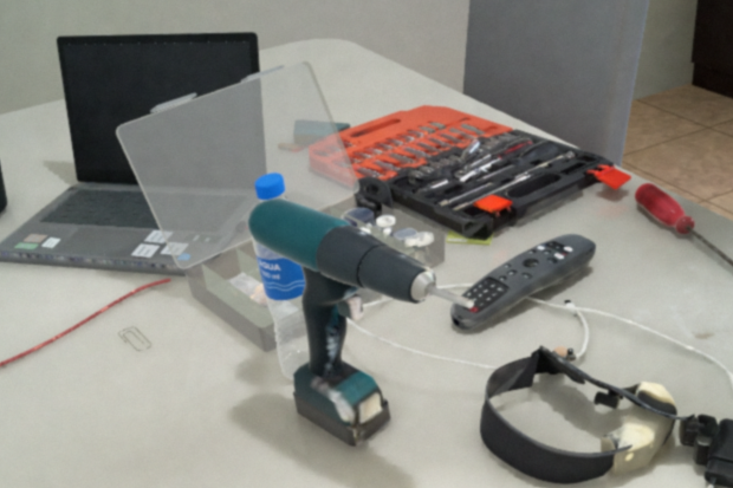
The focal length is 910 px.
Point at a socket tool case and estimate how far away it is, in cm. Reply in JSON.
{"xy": [412, 145], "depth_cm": 134.4}
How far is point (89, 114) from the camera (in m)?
1.348
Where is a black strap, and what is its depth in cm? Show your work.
Location: (565, 466)
Endpoints: (578, 483), (610, 385)
Size in the image = sqrt((610 - 578)^2 + (483 - 385)^2) = 103 px
True size ≈ 8.9 cm
Distance from the camera = focal length * true size / size in the image = 910 * 8.9 / 103 = 78.6 cm
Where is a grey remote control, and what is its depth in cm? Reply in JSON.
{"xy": [510, 284], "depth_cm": 97.1}
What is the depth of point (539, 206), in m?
1.155
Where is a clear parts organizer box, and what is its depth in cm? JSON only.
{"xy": [212, 201], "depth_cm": 110.1}
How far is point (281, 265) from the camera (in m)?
0.852
